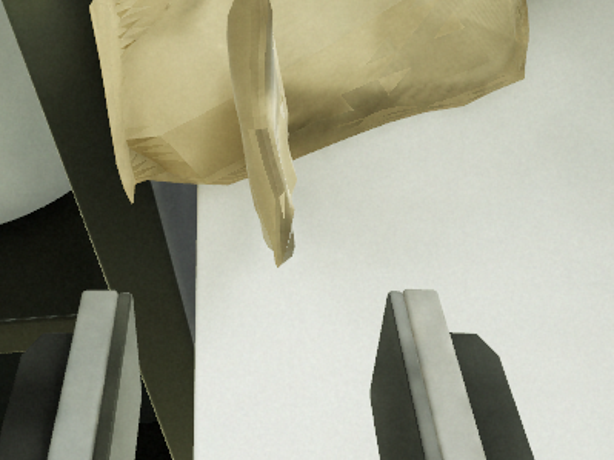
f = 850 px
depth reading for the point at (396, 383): 4.3 inches
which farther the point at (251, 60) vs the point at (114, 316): The point at (251, 60)
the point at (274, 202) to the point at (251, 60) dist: 1.2 inches
